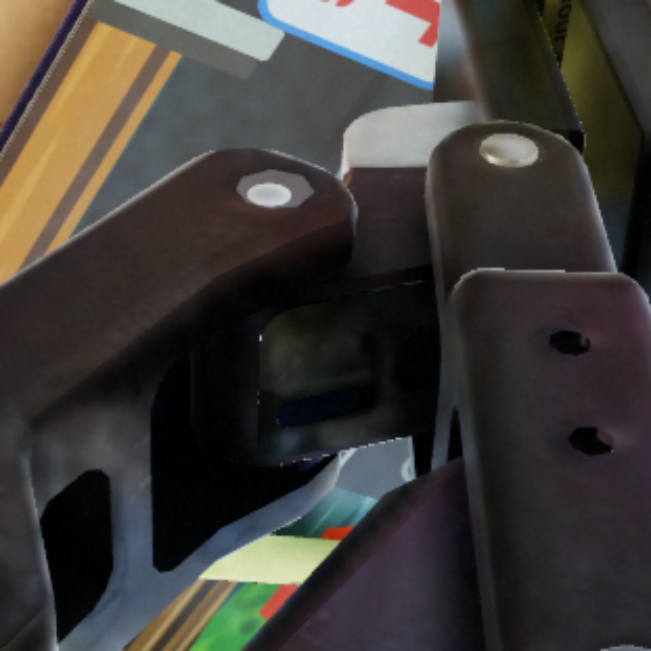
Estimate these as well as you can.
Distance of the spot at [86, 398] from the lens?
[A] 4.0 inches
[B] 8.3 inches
[A] 4.0 inches
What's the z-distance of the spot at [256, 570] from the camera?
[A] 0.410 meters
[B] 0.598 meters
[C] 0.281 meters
[C] 0.281 meters
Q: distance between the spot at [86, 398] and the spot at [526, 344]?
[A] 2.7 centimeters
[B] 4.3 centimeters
[A] 2.7 centimeters
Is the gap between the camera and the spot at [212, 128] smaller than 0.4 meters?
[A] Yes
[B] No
[A] Yes
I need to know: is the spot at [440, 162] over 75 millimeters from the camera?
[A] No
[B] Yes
[B] Yes
